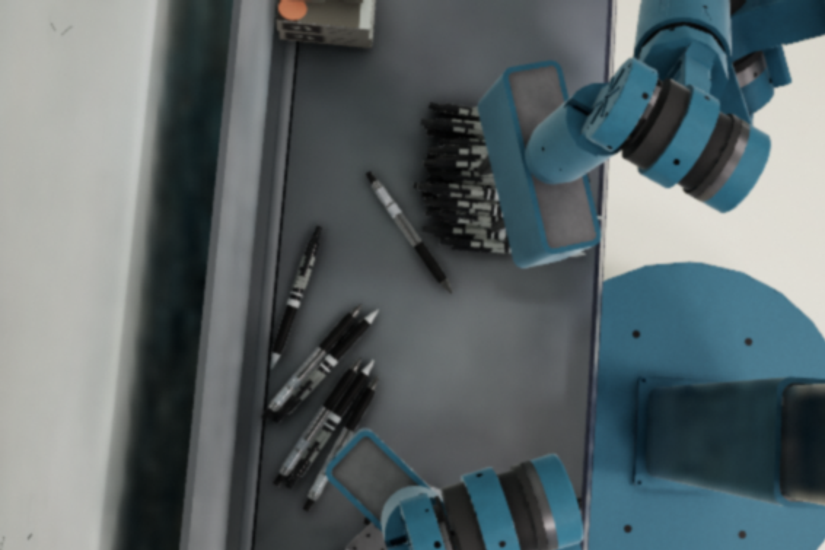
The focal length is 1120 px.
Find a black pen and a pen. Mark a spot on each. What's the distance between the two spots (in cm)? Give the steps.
Black pen: pixel (356, 385), depth ≈ 104.8 cm
Pen: pixel (349, 375), depth ≈ 104.8 cm
Difference in the image plane ≈ 1.2 cm
Depth difference = 104.8 - 104.8 = 0.0 cm
Straight-line distance = sqrt(difference in the image plane^2 + depth difference^2) = sqrt(1.2^2 + 0.0^2) = 1.2 cm
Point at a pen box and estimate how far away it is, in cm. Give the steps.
Pixel: (338, 24)
Edge pixels: (276, 19), (371, 19)
Size in pixels = 371 - 276 = 95 px
True size ≈ 8.7 cm
Depth = focal length * true size / size in pixels = 1120 * 8.7 / 95 = 102.6 cm
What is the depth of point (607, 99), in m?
0.683
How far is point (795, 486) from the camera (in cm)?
119.3
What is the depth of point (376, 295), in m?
1.070
